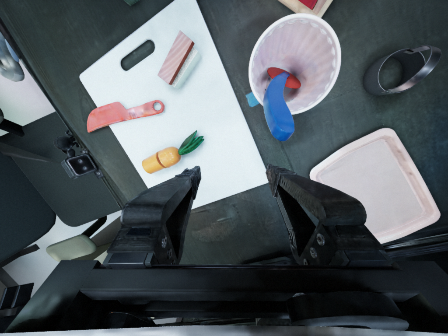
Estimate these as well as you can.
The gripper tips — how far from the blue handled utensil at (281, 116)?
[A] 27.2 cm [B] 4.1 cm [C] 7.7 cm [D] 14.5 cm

[C]

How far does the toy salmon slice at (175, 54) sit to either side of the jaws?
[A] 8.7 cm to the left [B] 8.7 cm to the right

[A]

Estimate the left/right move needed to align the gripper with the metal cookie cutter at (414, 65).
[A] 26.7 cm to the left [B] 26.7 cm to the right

[B]

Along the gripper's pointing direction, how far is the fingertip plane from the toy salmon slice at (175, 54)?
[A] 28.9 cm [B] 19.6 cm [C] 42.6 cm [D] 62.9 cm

[B]

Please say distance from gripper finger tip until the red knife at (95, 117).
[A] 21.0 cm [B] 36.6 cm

[B]

